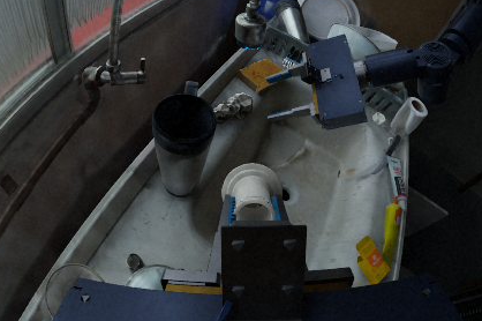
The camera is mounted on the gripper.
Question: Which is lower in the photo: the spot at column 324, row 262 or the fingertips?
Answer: the spot at column 324, row 262

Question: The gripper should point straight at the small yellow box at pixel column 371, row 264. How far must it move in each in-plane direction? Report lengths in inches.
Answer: right by 8.7 in, then down by 9.1 in

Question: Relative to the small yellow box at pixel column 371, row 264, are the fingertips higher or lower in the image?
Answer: higher

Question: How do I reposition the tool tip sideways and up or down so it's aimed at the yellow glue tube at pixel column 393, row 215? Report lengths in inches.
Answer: right by 11.6 in, then down by 7.2 in

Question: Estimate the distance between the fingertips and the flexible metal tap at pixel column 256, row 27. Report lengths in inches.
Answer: 10.9 in

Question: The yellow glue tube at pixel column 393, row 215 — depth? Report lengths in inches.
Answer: 18.6 in

